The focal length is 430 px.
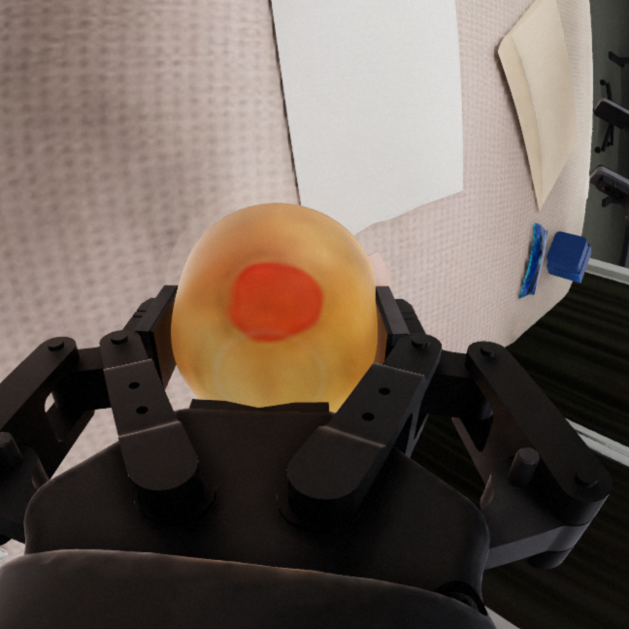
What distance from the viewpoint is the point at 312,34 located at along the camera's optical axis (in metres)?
0.26

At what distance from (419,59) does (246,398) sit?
0.35 metres

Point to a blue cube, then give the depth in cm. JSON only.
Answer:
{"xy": [568, 246], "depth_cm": 64.5}

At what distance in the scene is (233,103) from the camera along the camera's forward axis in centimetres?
24.8

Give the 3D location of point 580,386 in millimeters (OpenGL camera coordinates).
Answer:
(695, -215, -978)

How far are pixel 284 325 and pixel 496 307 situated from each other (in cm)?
54.8

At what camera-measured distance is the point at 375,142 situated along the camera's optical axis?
0.33 m

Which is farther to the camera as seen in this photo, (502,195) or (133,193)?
(502,195)

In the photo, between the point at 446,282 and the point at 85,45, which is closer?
the point at 85,45

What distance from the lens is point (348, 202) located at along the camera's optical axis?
33.7 cm

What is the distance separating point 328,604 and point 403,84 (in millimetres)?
380

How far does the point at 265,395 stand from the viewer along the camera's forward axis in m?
0.12

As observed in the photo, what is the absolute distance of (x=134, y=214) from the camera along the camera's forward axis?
236mm

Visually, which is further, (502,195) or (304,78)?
(502,195)

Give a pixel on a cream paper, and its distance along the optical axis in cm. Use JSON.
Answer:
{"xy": [528, 46], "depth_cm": 44.7}

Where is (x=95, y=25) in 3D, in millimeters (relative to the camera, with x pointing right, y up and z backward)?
(-122, 155, -176)

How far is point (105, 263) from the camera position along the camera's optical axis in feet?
0.77

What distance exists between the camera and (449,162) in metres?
0.41

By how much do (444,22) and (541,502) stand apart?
0.42m
